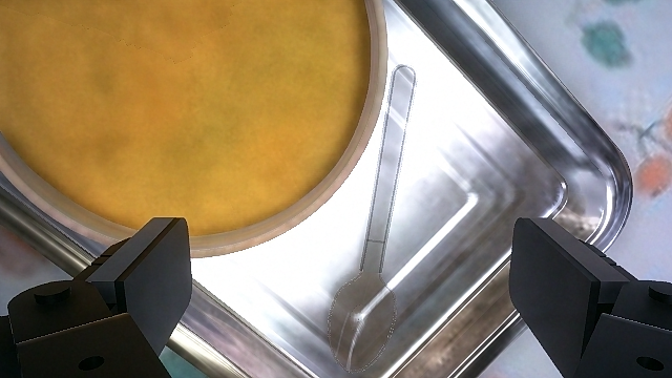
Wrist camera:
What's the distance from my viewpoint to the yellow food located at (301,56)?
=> 6.1 inches.
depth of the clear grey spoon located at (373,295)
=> 8.7 inches.
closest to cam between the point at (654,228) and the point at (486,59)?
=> The point at (486,59).
